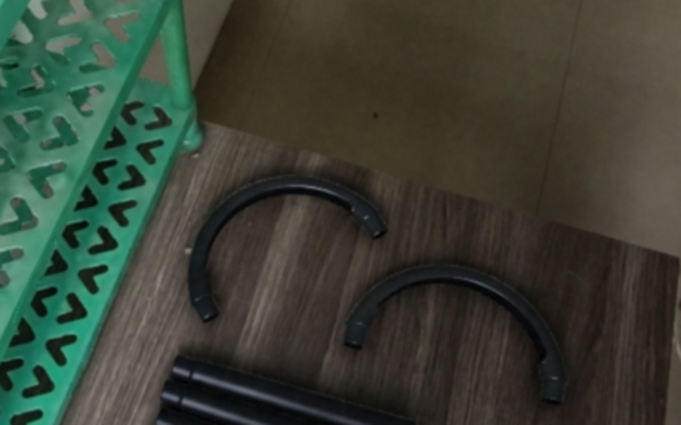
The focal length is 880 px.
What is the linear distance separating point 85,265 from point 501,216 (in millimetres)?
399

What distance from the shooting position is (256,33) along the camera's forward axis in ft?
5.966

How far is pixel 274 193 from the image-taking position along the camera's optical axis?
847 millimetres

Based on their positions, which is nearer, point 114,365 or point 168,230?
point 114,365

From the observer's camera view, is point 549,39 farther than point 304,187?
Yes

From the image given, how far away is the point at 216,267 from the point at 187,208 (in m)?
0.067

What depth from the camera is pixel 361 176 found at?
0.869 m

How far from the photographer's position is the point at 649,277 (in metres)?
0.864

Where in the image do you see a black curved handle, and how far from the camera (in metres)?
(401, 282), 0.805 metres

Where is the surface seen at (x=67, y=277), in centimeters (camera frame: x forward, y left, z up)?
(72.0, 22.9, -5.5)

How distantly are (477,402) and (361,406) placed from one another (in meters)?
0.107

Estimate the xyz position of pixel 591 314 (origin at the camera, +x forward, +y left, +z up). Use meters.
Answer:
(0.841, -0.229, -0.093)

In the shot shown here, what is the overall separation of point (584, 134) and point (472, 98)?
231 millimetres

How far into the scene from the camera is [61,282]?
0.718 meters

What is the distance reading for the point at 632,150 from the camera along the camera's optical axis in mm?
1813

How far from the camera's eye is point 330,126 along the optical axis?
1.748m

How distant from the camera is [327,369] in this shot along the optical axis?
2.580ft
